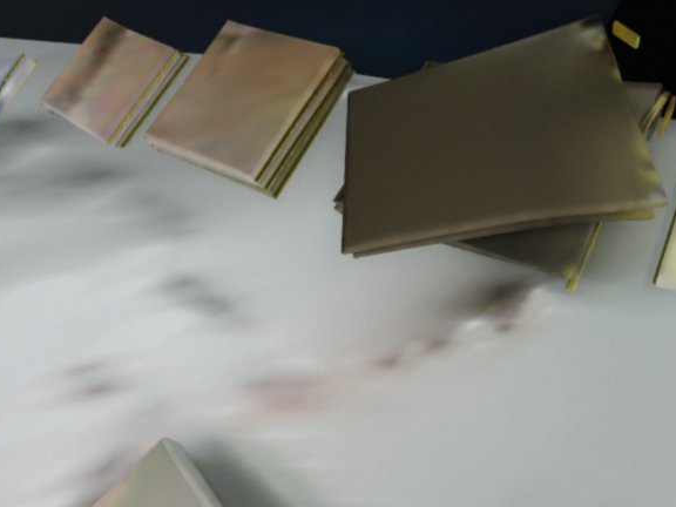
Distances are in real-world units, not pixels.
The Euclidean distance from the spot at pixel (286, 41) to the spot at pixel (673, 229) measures 0.876 metres.
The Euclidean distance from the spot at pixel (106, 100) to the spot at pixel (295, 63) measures 0.645 metres.
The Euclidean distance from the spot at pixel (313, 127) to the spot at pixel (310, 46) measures 0.189 metres.
